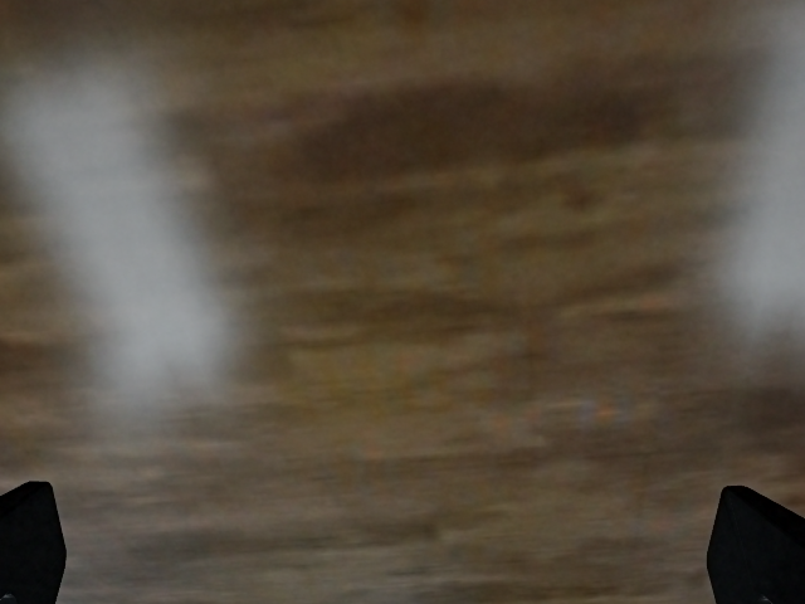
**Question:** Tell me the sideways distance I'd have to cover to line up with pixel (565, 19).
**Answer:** Right by 10 cm.

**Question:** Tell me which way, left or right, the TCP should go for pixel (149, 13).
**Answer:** Left.

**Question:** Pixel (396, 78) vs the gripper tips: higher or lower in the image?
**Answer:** Higher.

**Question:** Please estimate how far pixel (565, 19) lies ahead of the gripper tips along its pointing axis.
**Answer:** About 42 cm.

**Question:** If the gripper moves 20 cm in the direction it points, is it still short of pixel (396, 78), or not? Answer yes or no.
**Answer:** Yes.

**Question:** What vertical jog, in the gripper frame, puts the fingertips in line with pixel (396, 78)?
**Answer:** Down by 4 cm.

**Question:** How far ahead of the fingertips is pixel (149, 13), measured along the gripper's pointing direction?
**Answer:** About 42 cm.

